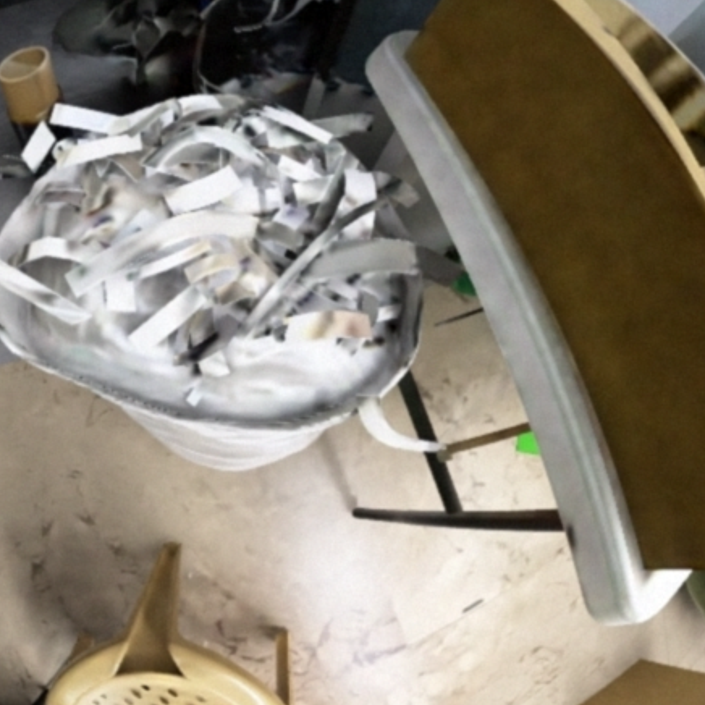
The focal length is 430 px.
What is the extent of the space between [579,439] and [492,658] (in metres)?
1.033

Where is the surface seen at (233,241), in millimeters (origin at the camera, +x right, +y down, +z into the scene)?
(-101, -94, 350)

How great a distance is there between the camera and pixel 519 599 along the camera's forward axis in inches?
39.58

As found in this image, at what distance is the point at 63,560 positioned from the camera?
0.717 metres

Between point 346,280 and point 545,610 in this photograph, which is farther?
point 545,610

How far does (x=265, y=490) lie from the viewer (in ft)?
2.962

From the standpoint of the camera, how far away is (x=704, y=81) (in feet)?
1.003

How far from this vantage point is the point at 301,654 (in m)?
0.816

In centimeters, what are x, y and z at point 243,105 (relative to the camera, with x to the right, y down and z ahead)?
(-12.8, -28.8, 44.1)

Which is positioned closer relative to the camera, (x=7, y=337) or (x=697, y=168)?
(x=697, y=168)

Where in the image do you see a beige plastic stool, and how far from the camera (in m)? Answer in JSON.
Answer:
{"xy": [115, 673], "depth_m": 0.368}

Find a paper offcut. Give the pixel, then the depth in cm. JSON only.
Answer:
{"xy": [118, 147], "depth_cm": 31.3}

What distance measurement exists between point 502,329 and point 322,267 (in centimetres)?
15.2

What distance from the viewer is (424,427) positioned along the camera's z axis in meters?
0.616

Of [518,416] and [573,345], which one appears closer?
[573,345]

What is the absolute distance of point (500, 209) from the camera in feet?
1.002

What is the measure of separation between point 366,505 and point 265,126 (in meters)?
0.822

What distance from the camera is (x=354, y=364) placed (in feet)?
1.240

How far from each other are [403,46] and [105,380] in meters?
0.407

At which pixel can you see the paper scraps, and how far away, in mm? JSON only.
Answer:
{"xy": [139, 236], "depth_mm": 290}
